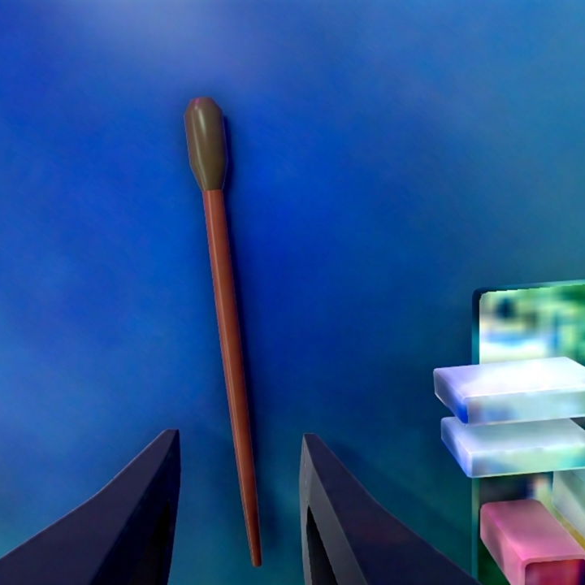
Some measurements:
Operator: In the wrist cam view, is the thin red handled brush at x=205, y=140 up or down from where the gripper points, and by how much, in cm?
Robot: 6.3 up
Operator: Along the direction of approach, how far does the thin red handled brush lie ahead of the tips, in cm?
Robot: 2.7
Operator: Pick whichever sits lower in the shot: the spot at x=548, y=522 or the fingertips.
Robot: the spot at x=548, y=522
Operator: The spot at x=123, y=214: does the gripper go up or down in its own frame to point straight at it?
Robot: up
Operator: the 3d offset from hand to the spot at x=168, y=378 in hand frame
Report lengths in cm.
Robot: 1.9 left, 0.5 up and 2.2 forward
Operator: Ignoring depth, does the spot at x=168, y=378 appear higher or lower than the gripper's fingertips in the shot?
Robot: higher
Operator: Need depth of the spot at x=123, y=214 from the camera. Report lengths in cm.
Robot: 12.5
